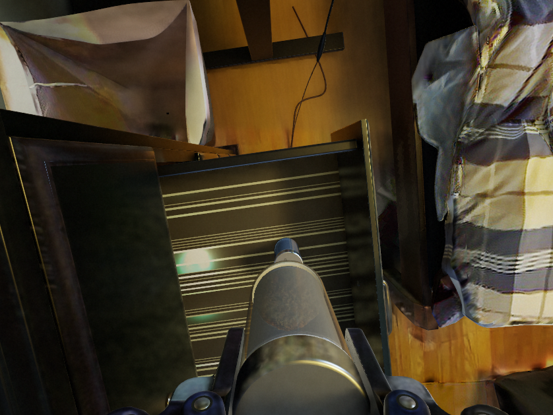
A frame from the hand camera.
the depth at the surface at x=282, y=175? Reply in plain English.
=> 543 mm.
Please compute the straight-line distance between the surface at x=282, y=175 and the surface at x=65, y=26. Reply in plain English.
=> The distance is about 676 mm.
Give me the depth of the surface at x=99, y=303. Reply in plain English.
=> Estimated at 218 mm.
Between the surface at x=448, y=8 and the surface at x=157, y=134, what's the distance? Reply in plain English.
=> Roughly 1072 mm in a straight line.
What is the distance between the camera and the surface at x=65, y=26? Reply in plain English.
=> It's roughly 749 mm from the lens.
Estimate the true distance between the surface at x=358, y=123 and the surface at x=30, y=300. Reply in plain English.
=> That's roughly 352 mm.
